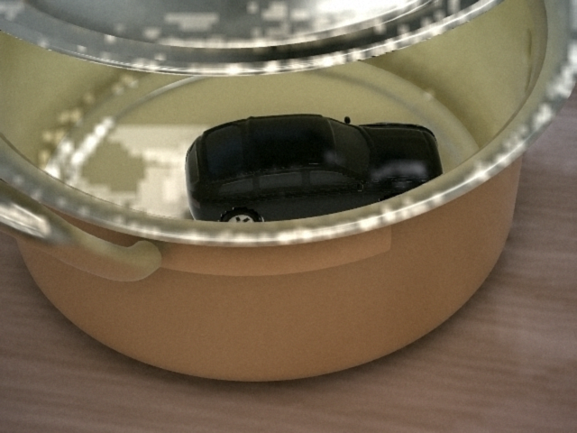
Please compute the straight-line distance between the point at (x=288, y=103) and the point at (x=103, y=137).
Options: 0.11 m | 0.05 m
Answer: 0.05 m
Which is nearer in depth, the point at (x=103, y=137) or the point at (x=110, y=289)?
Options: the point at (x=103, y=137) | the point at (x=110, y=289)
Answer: the point at (x=110, y=289)
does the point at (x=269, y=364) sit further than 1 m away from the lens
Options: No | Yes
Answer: No
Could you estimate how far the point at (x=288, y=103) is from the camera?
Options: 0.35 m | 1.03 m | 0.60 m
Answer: 0.60 m
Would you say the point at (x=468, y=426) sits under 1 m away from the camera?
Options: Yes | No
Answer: Yes
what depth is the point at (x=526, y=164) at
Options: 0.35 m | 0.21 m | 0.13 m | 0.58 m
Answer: 0.58 m
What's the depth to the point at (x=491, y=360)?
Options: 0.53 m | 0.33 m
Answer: 0.53 m
